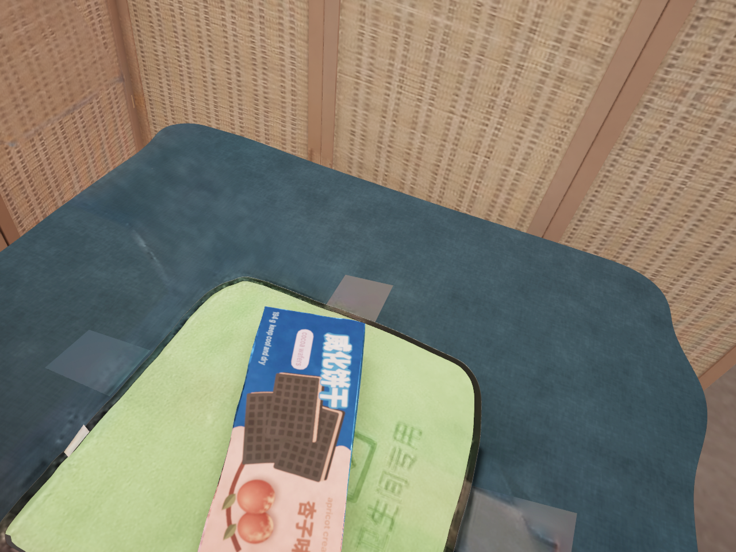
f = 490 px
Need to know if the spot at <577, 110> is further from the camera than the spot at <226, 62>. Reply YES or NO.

NO

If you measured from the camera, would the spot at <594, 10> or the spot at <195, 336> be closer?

The spot at <195, 336>

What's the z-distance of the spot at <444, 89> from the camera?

89.0 centimetres

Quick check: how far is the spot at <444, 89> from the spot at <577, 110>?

23.3 centimetres

